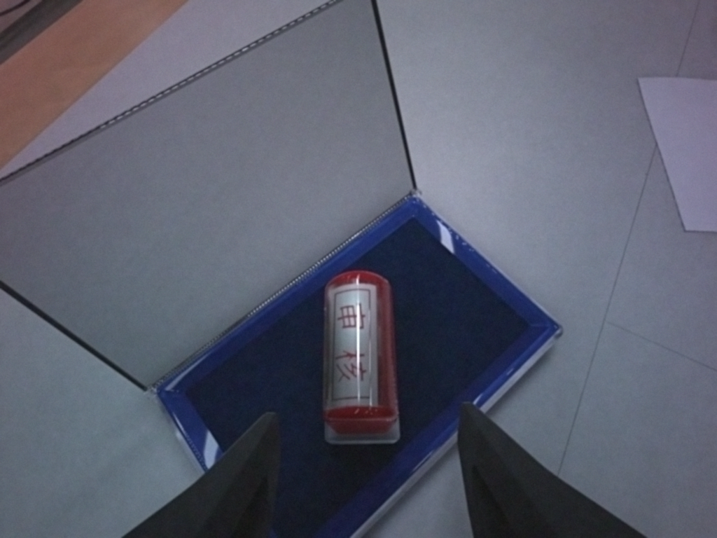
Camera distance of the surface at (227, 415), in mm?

149 mm

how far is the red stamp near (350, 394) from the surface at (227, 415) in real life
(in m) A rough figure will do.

0.07 m

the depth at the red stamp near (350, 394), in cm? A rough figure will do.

10 cm

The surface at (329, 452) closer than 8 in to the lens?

Yes

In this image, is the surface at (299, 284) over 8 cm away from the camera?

Yes

